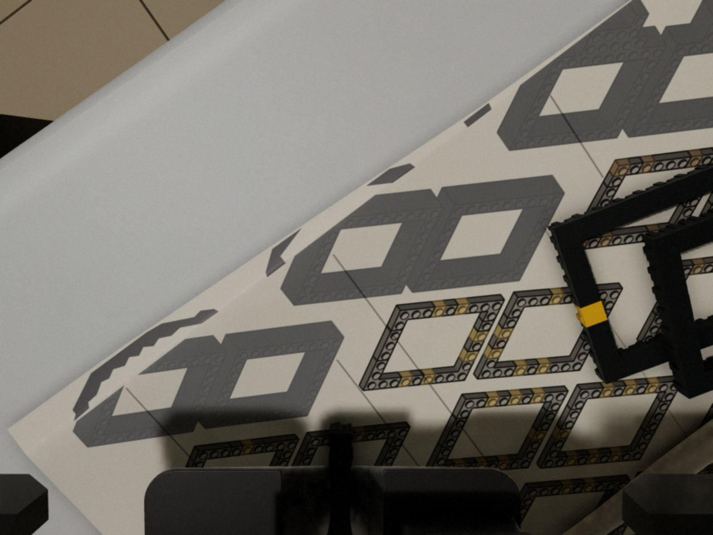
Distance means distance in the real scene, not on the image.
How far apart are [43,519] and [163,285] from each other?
0.097 m

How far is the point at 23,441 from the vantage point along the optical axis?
0.204 meters

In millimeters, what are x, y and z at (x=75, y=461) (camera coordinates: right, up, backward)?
(-95, -65, -205)

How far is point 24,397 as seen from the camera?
20.7 cm

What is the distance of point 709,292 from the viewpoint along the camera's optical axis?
0.657 feet

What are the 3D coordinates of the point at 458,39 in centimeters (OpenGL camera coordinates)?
(3.2, 7.1, -18.8)

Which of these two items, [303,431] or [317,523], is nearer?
[317,523]

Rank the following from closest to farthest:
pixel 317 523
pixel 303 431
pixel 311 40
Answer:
pixel 317 523 → pixel 311 40 → pixel 303 431

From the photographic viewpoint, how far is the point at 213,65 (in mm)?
189

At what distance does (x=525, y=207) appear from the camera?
19.5 centimetres

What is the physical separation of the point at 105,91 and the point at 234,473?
129 mm

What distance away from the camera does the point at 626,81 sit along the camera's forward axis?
0.188 m

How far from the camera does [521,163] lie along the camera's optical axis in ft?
0.631

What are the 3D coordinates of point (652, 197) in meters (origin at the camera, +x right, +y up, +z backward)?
(0.092, 0.022, -0.188)

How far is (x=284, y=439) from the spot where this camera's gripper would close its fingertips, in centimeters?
2.5

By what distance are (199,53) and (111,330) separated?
95mm

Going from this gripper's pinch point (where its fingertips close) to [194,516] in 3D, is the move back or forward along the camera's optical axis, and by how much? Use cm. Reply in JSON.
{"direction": "back", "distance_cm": 7.0}

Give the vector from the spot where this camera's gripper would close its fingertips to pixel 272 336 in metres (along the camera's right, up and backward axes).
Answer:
(-0.024, 0.046, -0.003)

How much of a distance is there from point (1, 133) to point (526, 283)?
0.591 metres

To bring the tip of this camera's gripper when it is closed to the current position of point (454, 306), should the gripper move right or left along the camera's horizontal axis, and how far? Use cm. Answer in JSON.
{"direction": "right", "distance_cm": 3.7}

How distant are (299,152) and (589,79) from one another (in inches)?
3.67

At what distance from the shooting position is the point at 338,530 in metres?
0.191

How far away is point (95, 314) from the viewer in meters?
0.202

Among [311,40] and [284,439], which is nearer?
[311,40]

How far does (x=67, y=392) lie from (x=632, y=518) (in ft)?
0.574

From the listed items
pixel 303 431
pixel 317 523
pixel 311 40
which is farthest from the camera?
pixel 303 431
